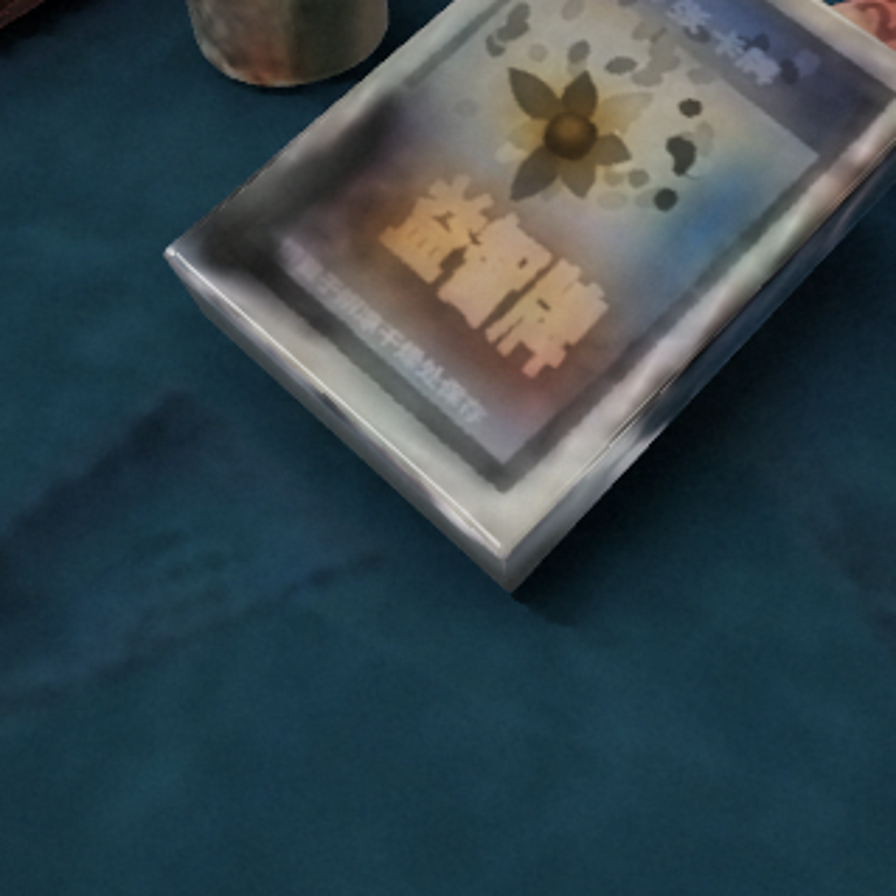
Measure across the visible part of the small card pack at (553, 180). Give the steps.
True size ≈ 6.2 cm
Edge pixels: (405, 42), (736, 350)
Size in the image = √((736 − 405)² + (350 − 42)²) = 452 px
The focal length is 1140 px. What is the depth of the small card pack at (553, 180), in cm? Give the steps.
Depth = focal length × true size ÷ size in the image = 1140 × 6.2 ÷ 452 = 15.6 cm
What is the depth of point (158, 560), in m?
0.157
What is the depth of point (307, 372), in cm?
14.2
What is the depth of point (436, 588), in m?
0.153
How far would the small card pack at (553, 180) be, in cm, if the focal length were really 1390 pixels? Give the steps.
Depth = focal length × true size ÷ size in the image = 1390 × 6.2 ÷ 452 = 19.1 cm
